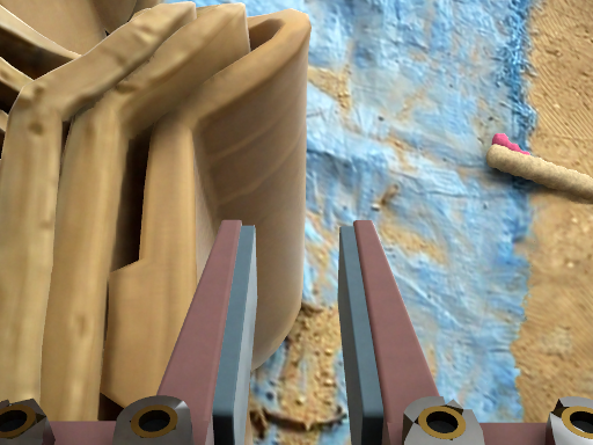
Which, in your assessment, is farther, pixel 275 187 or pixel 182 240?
pixel 275 187

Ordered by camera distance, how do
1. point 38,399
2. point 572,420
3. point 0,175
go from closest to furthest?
point 572,420
point 38,399
point 0,175

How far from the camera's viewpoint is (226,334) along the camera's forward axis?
115 mm

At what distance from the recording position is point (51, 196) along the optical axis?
179 millimetres

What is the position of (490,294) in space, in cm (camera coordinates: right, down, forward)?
(15.5, 5.8, 55.6)

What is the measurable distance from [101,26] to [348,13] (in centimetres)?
21.2

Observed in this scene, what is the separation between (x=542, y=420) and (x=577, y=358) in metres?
0.06

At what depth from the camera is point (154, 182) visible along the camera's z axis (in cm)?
19.7

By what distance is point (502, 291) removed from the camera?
1.825 ft

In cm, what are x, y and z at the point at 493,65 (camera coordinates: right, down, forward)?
(17.6, -14.0, 62.0)

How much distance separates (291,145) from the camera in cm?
27.4

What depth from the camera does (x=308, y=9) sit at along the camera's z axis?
601 mm

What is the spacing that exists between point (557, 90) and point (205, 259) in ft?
1.61

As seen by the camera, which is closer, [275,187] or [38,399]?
[38,399]

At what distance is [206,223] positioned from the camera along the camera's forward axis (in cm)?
25.5

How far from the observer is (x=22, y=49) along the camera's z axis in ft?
0.72

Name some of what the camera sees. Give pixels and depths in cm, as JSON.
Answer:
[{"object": "trimming knife", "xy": [568, 182], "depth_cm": 57.8}]

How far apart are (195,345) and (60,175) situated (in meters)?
0.09
